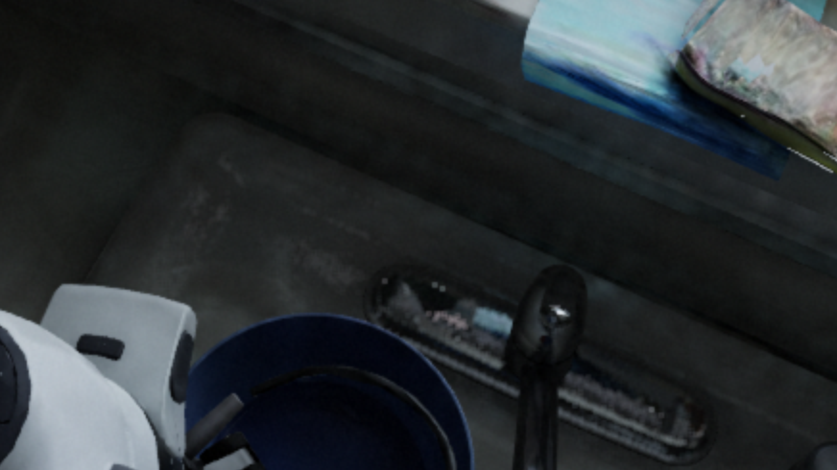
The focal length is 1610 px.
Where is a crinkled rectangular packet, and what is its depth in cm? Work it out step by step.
Location: (801, 77)
Edges: (764, 134), (832, 30)
Size in pixels = sqrt((832 - 764)^2 + (134 - 30)^2) = 124 px
True size: about 7.1 cm
Depth = focal length * true size / size in pixels = 1610 * 7.1 / 124 = 92.2 cm
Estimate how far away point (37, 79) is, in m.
1.245
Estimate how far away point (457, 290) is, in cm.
113.2
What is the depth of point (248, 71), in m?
1.221
